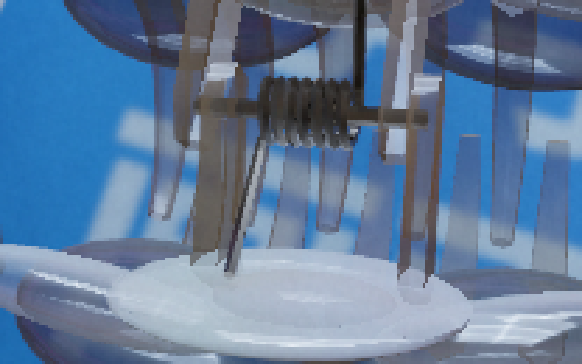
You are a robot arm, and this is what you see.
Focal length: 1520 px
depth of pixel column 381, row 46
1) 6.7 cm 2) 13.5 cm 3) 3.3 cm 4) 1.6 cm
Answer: 2) 13.5 cm
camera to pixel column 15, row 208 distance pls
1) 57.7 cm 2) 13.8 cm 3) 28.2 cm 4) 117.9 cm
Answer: 2) 13.8 cm
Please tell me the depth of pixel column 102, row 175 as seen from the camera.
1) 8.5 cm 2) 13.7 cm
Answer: 2) 13.7 cm
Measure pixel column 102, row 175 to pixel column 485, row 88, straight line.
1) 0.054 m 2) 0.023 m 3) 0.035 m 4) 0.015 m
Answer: 3) 0.035 m
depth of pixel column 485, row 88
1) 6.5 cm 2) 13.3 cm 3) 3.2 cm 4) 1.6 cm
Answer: 2) 13.3 cm
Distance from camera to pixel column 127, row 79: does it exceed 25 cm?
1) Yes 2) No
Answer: 2) No
